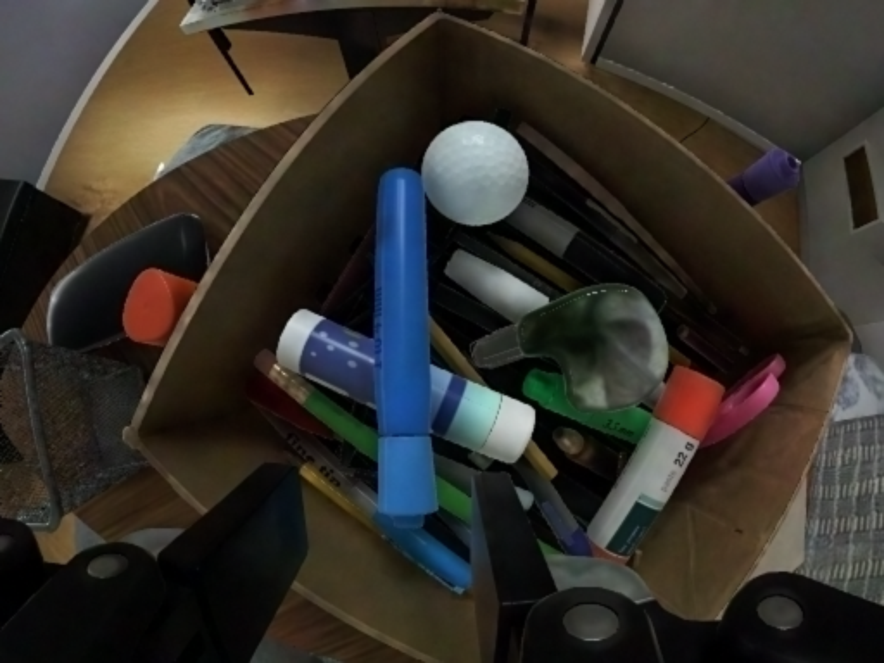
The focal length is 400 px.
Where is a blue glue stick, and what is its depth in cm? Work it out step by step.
Position in the image: (344, 358)
Endpoints: (322, 384), (348, 328)
Size in pixels = √((348 − 322)² + (384 − 328)²) = 62 px
Real size ≈ 2.2 cm
Distance from the camera = focal length × real size / size in pixels = 400 × 2.2 / 62 = 14.2 cm
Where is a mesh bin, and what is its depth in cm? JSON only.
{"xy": [26, 347], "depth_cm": 11.0}
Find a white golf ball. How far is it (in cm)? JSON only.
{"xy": [491, 168], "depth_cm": 12.9}
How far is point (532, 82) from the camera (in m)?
0.13
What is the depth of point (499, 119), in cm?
14.9
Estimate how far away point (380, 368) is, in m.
0.12
